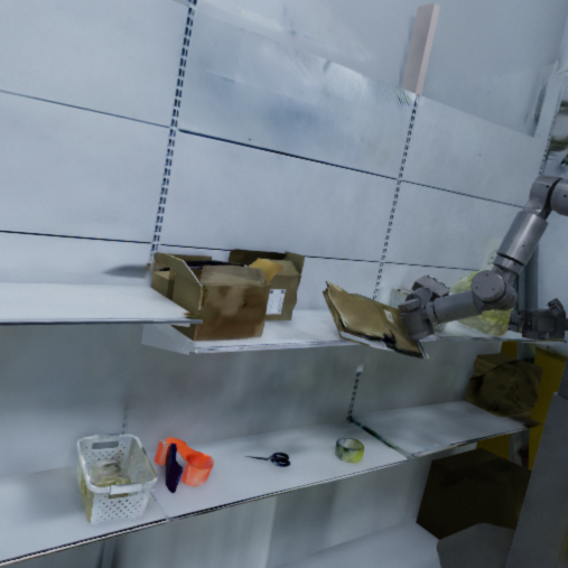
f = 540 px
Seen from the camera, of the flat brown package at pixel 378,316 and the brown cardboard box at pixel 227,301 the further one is the flat brown package.
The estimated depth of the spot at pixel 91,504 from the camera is 1.22 m.
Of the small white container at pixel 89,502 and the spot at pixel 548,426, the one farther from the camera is the spot at pixel 548,426.
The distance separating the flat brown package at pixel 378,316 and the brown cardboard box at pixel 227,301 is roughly 0.56 m.
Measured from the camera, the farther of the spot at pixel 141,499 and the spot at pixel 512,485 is the spot at pixel 512,485.
